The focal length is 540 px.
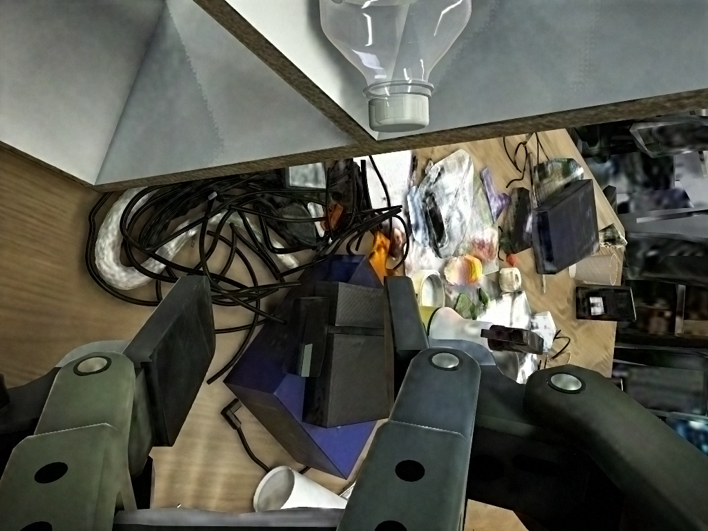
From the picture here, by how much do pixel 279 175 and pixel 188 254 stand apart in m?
0.14

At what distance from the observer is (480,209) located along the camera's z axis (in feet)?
3.50

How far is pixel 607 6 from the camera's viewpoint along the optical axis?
0.712 feet

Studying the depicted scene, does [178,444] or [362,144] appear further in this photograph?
[178,444]

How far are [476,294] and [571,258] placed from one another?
46.2cm

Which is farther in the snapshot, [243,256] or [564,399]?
[243,256]

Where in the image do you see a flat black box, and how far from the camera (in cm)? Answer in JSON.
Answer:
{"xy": [587, 303], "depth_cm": 155.7}

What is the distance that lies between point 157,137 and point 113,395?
37.4cm

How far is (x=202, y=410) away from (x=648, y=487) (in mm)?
554

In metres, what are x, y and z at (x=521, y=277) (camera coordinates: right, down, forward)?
(0.391, 0.028, 1.249)

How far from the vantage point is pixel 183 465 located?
550mm

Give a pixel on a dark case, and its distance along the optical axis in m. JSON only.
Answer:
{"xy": [566, 246], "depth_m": 1.352}

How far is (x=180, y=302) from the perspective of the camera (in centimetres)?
11.5

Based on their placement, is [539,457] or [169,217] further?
[169,217]

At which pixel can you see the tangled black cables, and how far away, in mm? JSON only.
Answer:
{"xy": [261, 188], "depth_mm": 595}

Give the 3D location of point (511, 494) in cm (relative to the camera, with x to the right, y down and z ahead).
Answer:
(2.5, 3.7, 8.7)

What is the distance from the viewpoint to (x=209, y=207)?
54.3cm

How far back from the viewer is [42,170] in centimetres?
44.0

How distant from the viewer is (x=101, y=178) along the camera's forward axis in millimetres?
453

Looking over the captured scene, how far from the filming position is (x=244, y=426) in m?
0.61
